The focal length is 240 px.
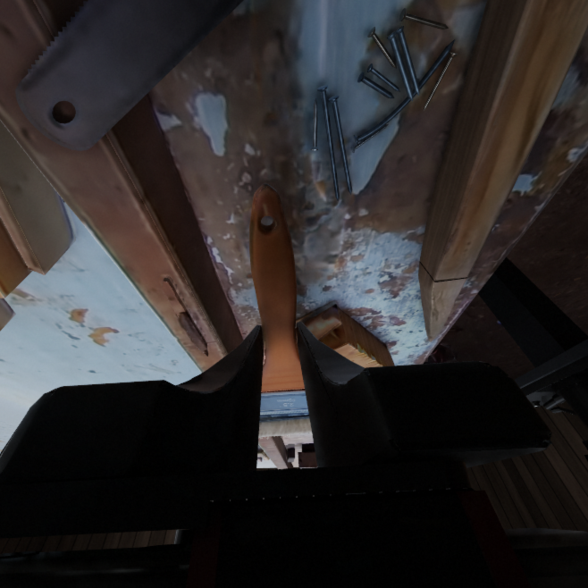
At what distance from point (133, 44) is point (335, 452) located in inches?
5.03

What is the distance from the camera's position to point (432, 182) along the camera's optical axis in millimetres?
148

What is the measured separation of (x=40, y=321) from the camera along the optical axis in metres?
0.229

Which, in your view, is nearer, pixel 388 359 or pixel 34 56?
pixel 34 56

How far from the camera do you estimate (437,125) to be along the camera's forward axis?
125mm

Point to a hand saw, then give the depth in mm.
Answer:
(171,16), 61 mm

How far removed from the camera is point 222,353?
0.203 m

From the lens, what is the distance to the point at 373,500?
0.090 ft

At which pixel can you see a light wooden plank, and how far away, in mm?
(538,29), 82 mm

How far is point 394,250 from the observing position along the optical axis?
0.616ft

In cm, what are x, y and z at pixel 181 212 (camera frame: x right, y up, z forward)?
(-6.7, 4.9, 13.4)

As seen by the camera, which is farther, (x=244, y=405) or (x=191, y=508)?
(x=244, y=405)

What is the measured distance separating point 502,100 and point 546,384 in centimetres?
42.6

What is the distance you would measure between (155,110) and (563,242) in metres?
1.724

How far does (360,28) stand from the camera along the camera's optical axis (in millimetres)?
95

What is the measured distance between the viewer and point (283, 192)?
0.146 metres

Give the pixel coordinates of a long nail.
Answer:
(349,186)

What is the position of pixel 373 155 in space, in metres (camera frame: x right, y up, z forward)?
(0.043, 0.079, 0.133)

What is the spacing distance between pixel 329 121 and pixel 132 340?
0.290 meters

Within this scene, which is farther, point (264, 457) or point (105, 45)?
point (264, 457)
